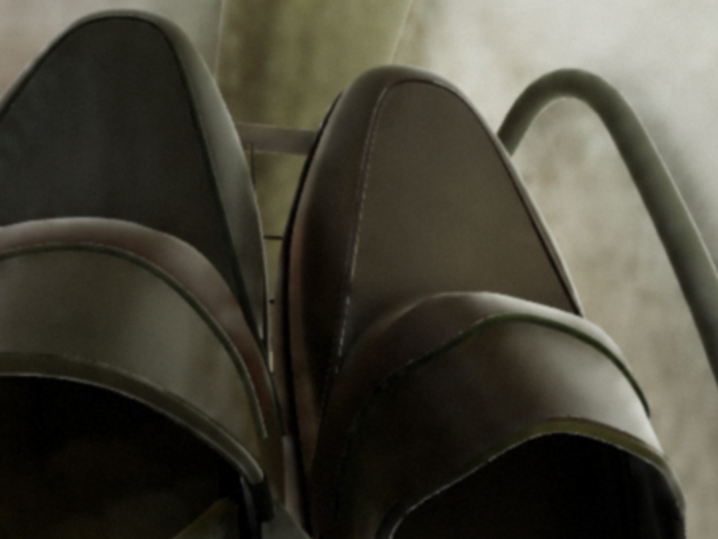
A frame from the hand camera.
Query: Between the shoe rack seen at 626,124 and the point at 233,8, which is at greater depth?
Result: It would be the point at 233,8.
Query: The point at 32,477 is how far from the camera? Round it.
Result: I'd say 12 cm.
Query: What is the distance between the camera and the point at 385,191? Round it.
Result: Estimated at 19 cm.
